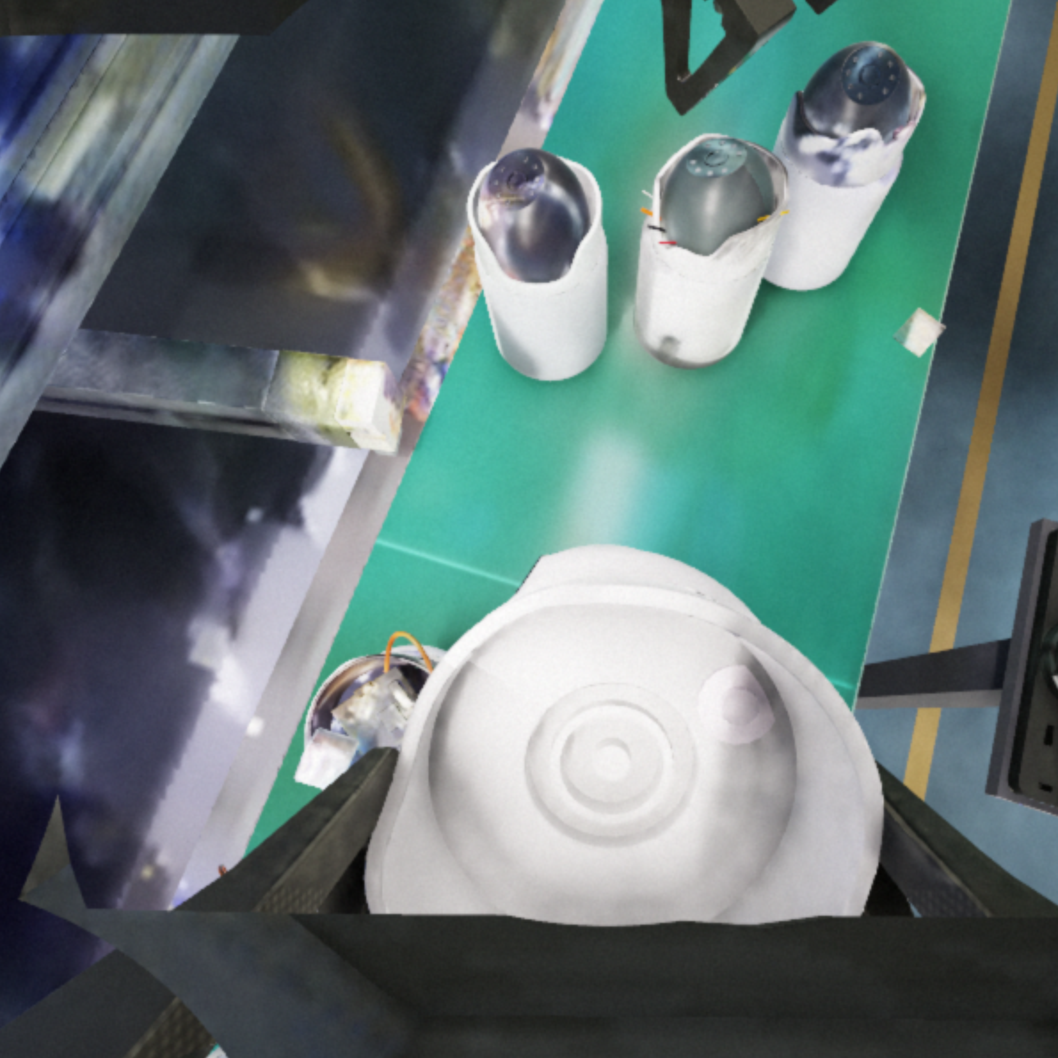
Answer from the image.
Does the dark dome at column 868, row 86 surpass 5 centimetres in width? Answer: Yes.
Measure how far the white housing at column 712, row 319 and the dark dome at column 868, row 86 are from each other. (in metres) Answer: About 0.154 metres.
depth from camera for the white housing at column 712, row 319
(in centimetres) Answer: About 39.1 centimetres.
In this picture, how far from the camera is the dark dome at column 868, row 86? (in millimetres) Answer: About 336 millimetres.
